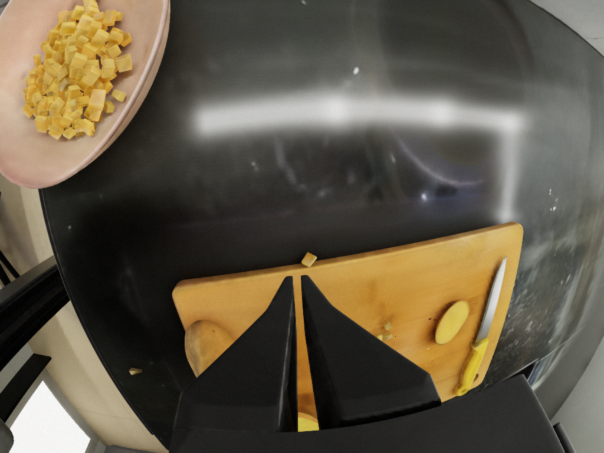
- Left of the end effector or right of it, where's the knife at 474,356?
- Right
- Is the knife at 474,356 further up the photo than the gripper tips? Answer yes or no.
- No
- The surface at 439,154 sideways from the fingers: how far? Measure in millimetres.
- 116 mm right
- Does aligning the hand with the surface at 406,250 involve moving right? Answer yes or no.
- Yes
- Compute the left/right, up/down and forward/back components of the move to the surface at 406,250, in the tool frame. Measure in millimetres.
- 86 mm right, 31 mm down and 68 mm forward
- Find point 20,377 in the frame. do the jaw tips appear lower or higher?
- Higher
